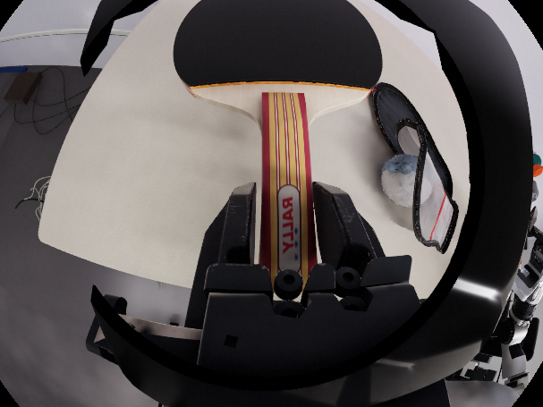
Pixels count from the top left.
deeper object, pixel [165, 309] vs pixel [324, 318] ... pixel [165, 309]
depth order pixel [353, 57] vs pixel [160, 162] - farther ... pixel [160, 162]
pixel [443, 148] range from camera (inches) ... 16.1
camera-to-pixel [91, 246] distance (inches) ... 6.0
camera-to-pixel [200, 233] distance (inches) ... 7.7
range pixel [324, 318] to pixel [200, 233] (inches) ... 7.2
